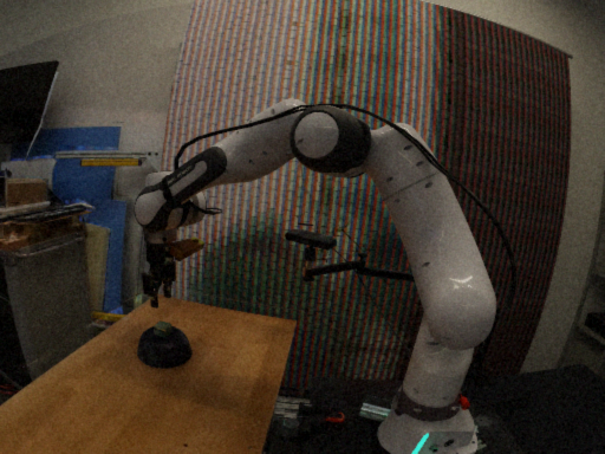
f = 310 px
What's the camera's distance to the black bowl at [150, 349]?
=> The depth is 27.9 inches.
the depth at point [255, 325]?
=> Close to 41.1 inches.
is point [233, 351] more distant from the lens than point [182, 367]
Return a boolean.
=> true
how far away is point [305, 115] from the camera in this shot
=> About 16.8 inches.
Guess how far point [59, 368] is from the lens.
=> Close to 22.5 inches.
